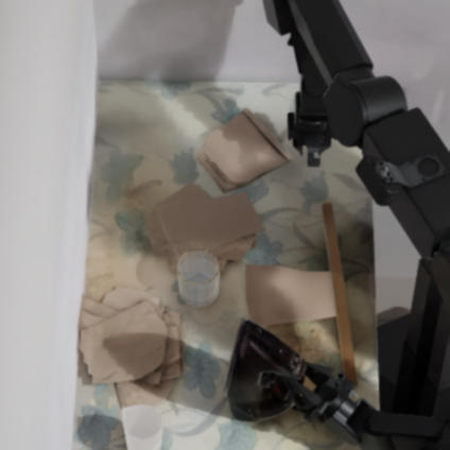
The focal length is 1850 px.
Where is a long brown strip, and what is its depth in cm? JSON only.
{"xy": [341, 318], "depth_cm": 380.1}
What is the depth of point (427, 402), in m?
4.012
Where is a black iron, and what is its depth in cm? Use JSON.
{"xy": [258, 362], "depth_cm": 350.4}
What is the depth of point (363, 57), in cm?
349.0
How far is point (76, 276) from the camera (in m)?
3.707
